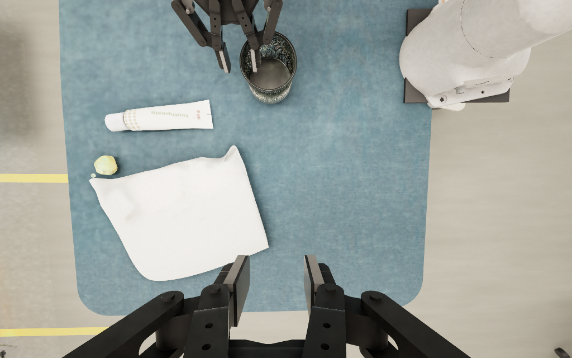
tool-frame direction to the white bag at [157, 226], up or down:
down
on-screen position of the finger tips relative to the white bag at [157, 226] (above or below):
below
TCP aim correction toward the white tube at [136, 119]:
0.26 meters left, then 0.13 meters up
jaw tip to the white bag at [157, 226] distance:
0.39 meters
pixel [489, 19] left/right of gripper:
right
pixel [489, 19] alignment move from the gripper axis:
0.25 meters right, then 0.23 meters up
